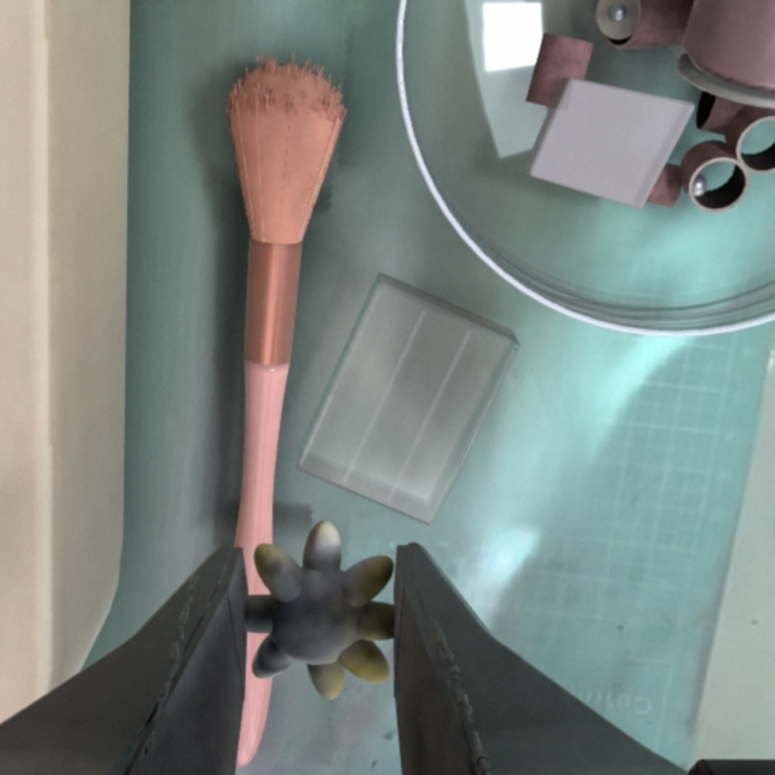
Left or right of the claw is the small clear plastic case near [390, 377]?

right

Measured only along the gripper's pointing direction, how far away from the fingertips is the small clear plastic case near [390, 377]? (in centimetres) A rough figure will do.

~11 cm

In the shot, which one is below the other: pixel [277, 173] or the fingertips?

the fingertips

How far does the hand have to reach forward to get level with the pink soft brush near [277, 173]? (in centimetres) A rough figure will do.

~14 cm

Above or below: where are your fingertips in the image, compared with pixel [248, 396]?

below

